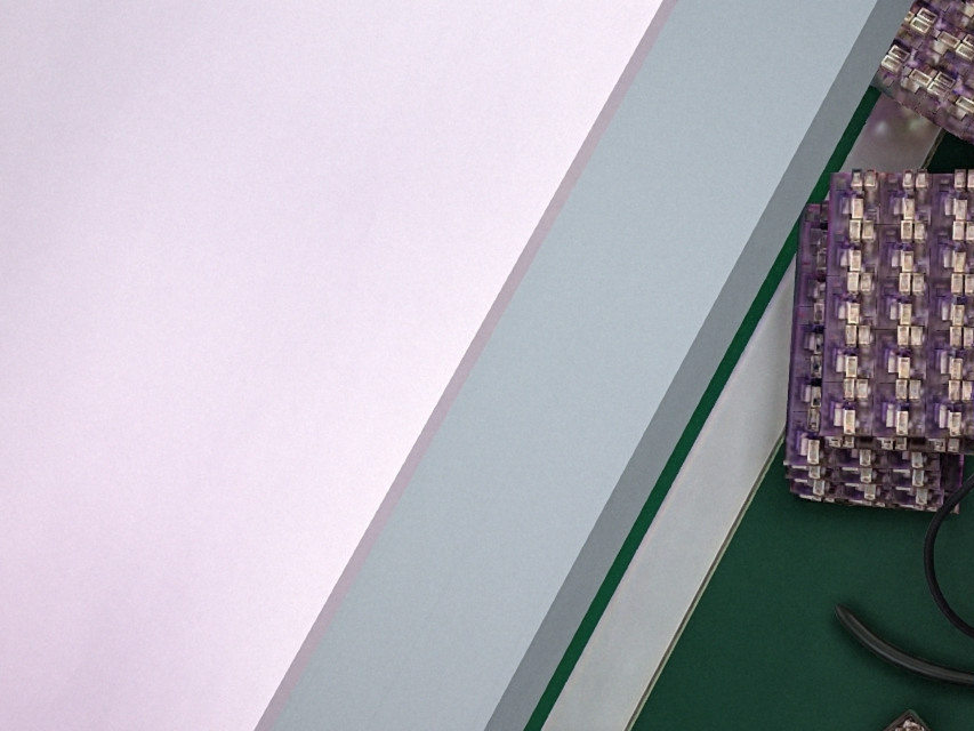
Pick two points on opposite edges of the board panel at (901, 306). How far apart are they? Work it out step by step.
Real size ≈ 14.2 cm
Endpoints: (898, 437), (905, 169)
Apparent size = √((905 − 898)² + (437 − 169)²) = 268 px
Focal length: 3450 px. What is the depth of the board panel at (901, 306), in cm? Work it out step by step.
Depth = focal length × real size ÷ apparent size = 3450 × 14.2 ÷ 268 = 182.8 cm
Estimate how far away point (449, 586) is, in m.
0.785
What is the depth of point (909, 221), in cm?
174.8
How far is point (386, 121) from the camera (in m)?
1.360
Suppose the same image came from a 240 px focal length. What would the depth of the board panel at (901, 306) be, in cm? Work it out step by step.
Depth = focal length × real size ÷ apparent size = 240 × 14.2 ÷ 268 = 12.7 cm
